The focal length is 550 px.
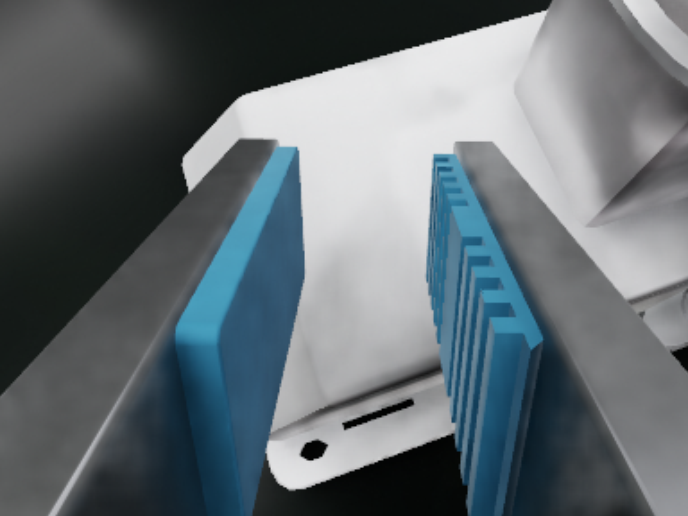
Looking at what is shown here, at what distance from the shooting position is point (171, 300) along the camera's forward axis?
0.131 ft

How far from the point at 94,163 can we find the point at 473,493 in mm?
154

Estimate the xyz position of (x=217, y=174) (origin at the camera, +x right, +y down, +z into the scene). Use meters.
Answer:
(-0.015, -0.010, 0.065)

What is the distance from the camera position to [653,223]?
109 millimetres

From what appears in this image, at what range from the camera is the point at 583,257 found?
0.148 ft

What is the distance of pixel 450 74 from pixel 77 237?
0.111 m

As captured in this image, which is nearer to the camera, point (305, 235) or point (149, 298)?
point (149, 298)

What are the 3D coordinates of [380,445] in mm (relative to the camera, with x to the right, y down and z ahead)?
(9, 44, 129)

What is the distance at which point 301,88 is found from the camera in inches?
4.83

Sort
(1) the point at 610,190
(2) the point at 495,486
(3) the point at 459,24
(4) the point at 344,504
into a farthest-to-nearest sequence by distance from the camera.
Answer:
1. (3) the point at 459,24
2. (4) the point at 344,504
3. (1) the point at 610,190
4. (2) the point at 495,486

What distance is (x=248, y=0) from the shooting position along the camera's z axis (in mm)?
182

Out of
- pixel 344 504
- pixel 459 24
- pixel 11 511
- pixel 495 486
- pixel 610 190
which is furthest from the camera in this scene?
pixel 459 24

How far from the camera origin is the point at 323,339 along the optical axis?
0.344 feet

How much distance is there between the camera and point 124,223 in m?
0.160

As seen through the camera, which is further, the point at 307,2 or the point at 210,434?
the point at 307,2

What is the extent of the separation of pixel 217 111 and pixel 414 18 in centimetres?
7.1

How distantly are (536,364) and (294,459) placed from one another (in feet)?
0.335

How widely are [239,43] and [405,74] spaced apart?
7.7cm

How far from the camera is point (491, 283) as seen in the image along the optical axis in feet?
0.149

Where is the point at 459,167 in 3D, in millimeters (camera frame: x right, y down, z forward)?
(15, -12, 71)

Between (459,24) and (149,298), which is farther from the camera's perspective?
(459,24)

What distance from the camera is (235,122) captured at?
12.3 centimetres

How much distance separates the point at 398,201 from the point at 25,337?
4.24 inches
